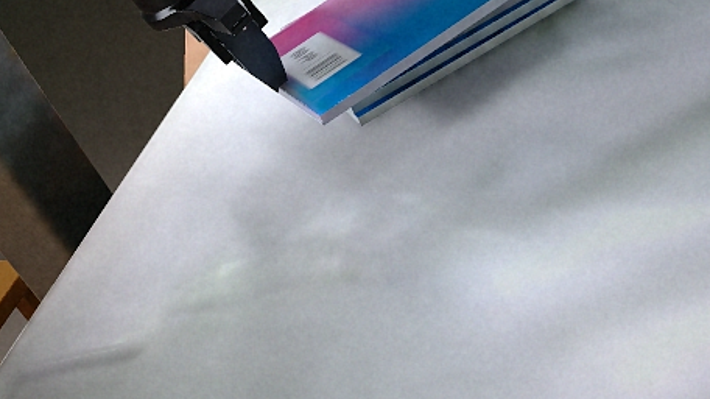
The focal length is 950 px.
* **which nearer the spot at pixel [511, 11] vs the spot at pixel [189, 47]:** The spot at pixel [511, 11]
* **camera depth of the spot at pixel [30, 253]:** 94.4 cm
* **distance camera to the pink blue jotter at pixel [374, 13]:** 69.9 cm
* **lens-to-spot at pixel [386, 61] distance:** 63.8 cm
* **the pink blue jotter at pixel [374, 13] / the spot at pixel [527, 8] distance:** 11.0 cm
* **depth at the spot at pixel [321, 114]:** 61.8 cm
